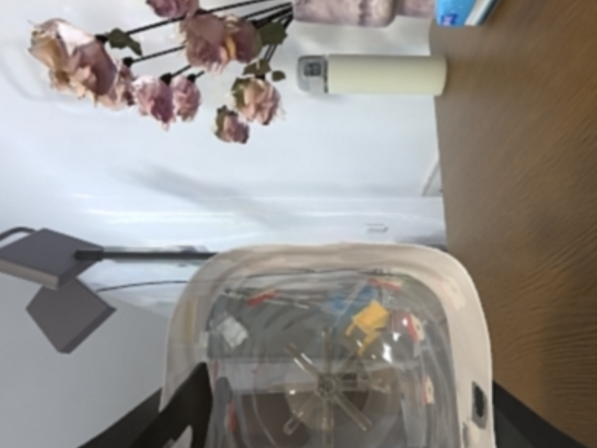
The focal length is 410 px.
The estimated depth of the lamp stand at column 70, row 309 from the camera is 107.0cm.
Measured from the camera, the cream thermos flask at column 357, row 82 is 66.8cm away.
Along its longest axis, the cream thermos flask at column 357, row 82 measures 18.9cm.
